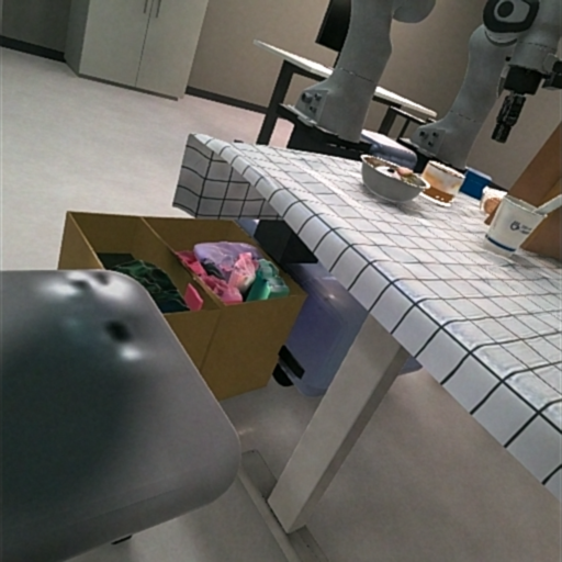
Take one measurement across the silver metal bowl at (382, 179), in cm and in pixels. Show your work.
Physical size ≈ 11.0 cm
Opposite edges: (361, 167), (418, 195)
Apparent size = √((418 − 361)² + (195 − 167)²) = 64 px
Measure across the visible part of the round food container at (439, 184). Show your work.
Physical size ≈ 7.9 cm
Opposite edges: (423, 172), (458, 189)
Apparent size = √((458 − 423)² + (189 − 172)²) = 39 px
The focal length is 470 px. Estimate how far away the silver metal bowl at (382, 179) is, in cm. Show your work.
Depth = focal length × physical size ÷ apparent size = 470 × 11.0 ÷ 64 = 80.8 cm
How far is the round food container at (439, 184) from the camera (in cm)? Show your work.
Depth = focal length × physical size ÷ apparent size = 470 × 7.9 ÷ 39 = 95.2 cm
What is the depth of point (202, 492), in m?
0.494
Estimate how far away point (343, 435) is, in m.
0.826
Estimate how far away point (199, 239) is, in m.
1.420
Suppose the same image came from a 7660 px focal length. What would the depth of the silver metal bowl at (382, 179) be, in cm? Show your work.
Depth = focal length × physical size ÷ apparent size = 7660 × 11.0 ÷ 64 = 1316.6 cm
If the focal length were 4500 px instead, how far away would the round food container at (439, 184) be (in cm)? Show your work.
Depth = focal length × physical size ÷ apparent size = 4500 × 7.9 ÷ 39 = 911.5 cm
